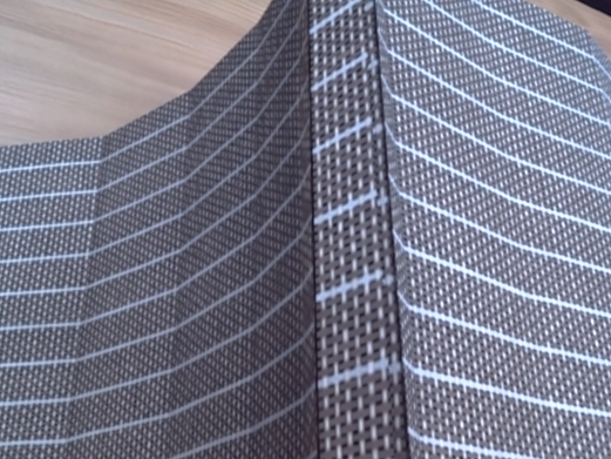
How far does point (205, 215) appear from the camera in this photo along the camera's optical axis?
22.4 centimetres

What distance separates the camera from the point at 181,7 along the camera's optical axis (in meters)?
0.390

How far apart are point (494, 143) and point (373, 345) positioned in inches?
4.10

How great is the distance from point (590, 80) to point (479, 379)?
0.390ft

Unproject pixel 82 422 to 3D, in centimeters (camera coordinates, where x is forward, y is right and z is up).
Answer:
(22.7, -6.7, -5.8)

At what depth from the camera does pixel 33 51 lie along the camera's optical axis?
33.9 centimetres

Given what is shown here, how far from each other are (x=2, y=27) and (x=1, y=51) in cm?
1.3

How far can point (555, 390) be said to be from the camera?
16.2cm

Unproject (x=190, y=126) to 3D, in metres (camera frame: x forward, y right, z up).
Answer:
(0.252, -0.038, 0.034)

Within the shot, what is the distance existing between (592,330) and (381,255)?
93 millimetres

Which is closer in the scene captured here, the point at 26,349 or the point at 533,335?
the point at 533,335

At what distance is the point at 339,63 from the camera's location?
0.124 metres

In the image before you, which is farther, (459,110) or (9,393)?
(9,393)

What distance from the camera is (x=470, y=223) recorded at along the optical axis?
0.168 meters

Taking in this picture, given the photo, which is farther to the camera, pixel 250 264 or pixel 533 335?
pixel 250 264

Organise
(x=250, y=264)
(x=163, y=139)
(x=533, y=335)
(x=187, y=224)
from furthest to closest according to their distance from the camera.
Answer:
(x=163, y=139), (x=187, y=224), (x=250, y=264), (x=533, y=335)

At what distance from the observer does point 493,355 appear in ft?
0.505

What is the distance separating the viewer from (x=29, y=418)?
9.19 inches

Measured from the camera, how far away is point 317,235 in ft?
0.371

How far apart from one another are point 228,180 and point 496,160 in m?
0.077

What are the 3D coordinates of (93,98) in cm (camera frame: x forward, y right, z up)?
(34.3, -9.4, 5.8)

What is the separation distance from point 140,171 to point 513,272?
5.50 inches

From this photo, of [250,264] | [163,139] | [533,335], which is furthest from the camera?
[163,139]
